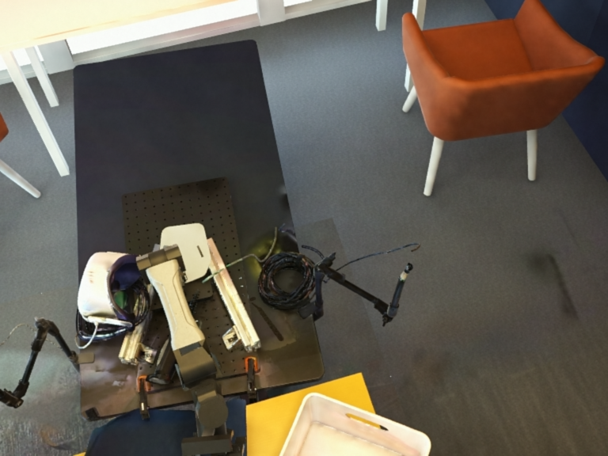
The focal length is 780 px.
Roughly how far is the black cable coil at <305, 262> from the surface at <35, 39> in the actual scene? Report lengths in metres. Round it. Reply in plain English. As the crow flies, the black cable coil at <305, 262> to the surface at <35, 39> is 1.3 m.
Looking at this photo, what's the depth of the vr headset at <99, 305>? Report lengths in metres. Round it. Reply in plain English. Measured from the camera, the vr headset at <99, 305> is 1.9 m away.
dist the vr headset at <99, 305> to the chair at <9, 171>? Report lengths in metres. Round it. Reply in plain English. Measured point to point, the vr headset at <99, 305> and the chair at <9, 171> are 1.3 m apart.
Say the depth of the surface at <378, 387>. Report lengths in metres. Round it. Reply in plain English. By my estimate, the surface at <378, 387> is 2.7 m from the camera.
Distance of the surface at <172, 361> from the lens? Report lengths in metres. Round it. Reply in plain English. Seen from the camera, the surface at <172, 361> lies at a depth of 1.9 m.
